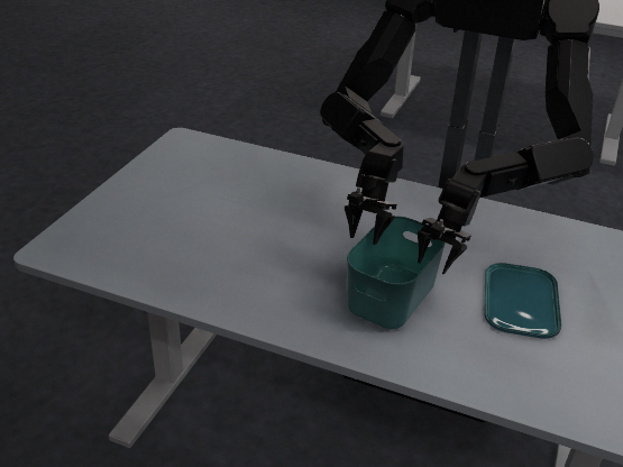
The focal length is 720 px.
In camera coordinates, the teal plastic lid seen at (x=534, y=314) has a depth of 1.69 m.
The Euclidean distance from point (x=608, y=282) to the teal plastic lid seen at (x=534, y=314) measures 0.26 m.
Looking at point (x=145, y=300) and point (x=486, y=119), the camera sits closer to point (x=145, y=300).
Between point (x=179, y=381) and point (x=382, y=331), the one that comes first in depth is point (x=382, y=331).
Along the camera's viewing axis, point (x=608, y=282) is 1.81 m out.
